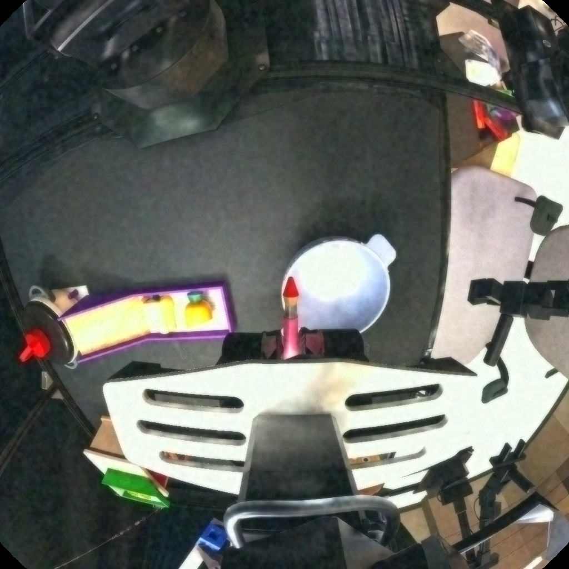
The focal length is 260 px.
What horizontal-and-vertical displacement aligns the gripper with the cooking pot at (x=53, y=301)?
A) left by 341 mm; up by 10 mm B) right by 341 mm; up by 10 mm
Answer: A) left by 341 mm; up by 10 mm
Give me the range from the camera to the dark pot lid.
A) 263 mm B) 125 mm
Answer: A) 263 mm
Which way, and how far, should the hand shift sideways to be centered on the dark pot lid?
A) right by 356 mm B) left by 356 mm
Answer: B) left by 356 mm
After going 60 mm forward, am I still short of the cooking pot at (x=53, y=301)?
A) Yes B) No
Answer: A) Yes
